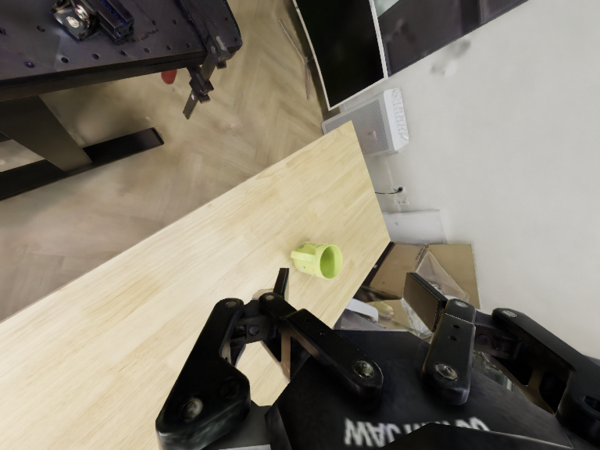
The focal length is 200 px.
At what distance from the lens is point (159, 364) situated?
13.86 inches

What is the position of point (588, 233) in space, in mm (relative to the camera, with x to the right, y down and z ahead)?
(1637, 47, 1156)

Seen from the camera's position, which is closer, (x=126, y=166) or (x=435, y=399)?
(x=435, y=399)

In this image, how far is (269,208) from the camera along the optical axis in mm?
488

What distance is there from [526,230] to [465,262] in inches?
15.40

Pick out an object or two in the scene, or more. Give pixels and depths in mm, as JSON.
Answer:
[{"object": "lime-green mug", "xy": [328, 266], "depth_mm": 540}, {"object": "monitor", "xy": [351, 44], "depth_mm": 1177}]

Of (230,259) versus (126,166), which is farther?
(126,166)

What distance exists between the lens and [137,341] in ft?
1.09

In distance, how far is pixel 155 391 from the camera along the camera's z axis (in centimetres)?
34.9

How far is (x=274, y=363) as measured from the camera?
1.654 ft

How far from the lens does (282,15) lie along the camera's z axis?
1.31 m

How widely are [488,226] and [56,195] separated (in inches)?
91.87

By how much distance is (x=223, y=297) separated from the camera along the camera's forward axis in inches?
16.59

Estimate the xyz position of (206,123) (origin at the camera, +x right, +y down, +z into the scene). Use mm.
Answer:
(-472, -515, 1030)

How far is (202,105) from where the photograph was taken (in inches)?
40.02

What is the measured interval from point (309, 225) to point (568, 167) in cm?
150.1

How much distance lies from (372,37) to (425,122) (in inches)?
24.19

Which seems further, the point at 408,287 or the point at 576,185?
the point at 576,185
